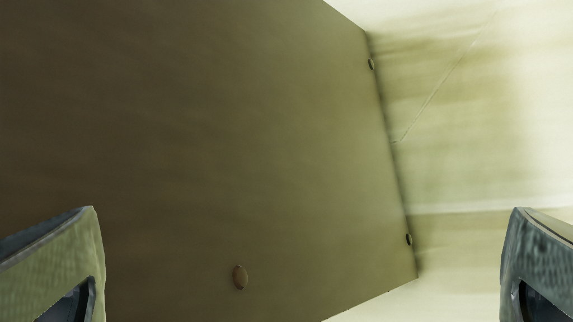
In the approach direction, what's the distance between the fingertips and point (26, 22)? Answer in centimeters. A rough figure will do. That'd be 9 cm.
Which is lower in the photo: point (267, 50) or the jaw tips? The jaw tips are lower in the photo.
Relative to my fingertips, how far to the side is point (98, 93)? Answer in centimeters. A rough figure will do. My estimate is 6 cm left.
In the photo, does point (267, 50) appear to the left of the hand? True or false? True
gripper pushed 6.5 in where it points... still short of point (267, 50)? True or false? True
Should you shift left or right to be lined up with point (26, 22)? left
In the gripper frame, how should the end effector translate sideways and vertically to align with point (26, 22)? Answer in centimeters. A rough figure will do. The alignment correction needed for point (26, 22) in the gripper's frame is 8 cm left and 1 cm up.
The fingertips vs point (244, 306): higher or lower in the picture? The fingertips are higher in the picture.
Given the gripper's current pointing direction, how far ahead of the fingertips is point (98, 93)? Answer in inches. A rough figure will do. Roughly 4 in.
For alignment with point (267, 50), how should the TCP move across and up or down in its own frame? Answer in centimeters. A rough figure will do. It's 1 cm left and 4 cm down in the gripper's frame.
